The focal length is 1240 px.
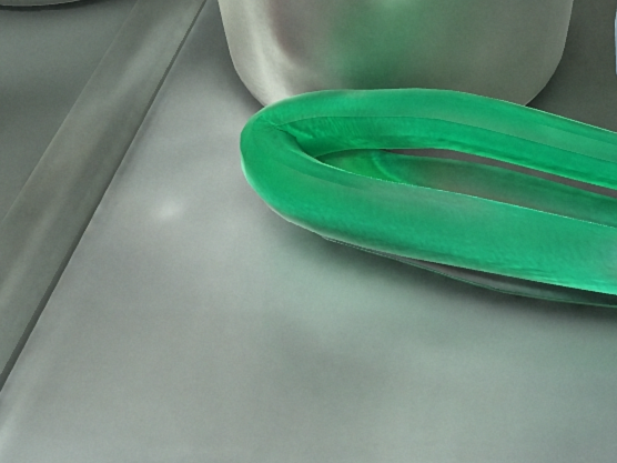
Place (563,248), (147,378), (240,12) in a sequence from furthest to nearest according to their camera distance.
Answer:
1. (240,12)
2. (147,378)
3. (563,248)

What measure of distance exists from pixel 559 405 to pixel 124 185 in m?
0.172

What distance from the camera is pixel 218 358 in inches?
14.90

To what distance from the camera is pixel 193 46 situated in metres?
0.490

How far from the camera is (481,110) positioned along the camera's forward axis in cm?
36.6

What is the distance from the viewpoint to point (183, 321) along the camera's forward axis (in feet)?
1.280

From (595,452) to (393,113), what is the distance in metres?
0.117

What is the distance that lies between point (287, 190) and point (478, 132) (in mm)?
60

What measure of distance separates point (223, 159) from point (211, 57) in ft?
0.196

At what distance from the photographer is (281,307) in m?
0.390

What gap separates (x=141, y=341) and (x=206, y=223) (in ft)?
0.172

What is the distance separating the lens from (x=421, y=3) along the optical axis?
0.386m

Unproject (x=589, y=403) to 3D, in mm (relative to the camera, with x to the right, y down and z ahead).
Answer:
(81, 50, 353)

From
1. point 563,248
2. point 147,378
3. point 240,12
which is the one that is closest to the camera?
point 563,248

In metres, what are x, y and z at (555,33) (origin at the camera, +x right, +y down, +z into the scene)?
(0.086, -0.069, 0.431)

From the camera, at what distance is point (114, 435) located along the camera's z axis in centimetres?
36.2

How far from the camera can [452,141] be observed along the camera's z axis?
0.372m

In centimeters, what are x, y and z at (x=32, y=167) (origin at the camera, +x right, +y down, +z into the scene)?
(-10.2, -2.4, 47.2)

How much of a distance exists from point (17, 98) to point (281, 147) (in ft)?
0.527

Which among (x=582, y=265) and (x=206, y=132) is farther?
(x=206, y=132)

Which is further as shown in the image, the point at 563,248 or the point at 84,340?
the point at 84,340

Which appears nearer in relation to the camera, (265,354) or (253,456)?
(253,456)

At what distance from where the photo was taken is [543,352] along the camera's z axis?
36.8 cm
